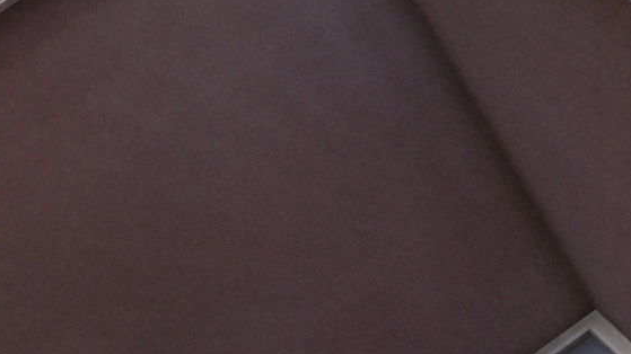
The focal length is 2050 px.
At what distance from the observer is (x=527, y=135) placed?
27.7 centimetres

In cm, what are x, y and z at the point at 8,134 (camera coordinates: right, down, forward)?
(-4.2, -0.6, 27.9)

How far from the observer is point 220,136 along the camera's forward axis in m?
0.289

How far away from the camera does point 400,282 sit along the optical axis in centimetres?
30.7

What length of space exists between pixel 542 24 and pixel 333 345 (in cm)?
9.5

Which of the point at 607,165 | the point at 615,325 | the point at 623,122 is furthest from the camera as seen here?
the point at 615,325

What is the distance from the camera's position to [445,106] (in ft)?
0.981

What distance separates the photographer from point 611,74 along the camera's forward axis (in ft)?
0.694

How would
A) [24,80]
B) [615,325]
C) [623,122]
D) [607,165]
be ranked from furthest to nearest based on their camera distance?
[615,325]
[24,80]
[607,165]
[623,122]

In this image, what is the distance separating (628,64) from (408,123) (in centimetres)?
9.7

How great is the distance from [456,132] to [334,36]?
0.083ft

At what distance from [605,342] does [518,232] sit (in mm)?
22

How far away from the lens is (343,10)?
28.8cm

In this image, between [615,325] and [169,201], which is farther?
[615,325]

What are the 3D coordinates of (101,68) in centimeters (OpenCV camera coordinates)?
(-2.9, -1.5, 28.0)

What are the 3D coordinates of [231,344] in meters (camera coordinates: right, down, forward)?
(-0.012, 0.025, 0.302)

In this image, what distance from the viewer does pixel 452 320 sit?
0.313 m

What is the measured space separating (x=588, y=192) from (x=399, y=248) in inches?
1.88

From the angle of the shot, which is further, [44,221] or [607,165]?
[44,221]

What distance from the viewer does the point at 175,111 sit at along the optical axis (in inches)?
11.24

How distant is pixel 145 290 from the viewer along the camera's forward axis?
294 mm

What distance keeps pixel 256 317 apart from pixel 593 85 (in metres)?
0.093

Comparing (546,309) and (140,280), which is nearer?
(140,280)
